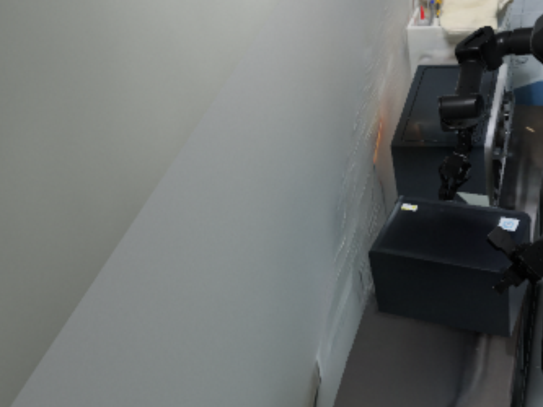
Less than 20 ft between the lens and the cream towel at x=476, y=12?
Yes.
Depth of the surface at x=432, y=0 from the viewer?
About 9.3 ft.
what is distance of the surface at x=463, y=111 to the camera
I'd estimate 7.3 ft.
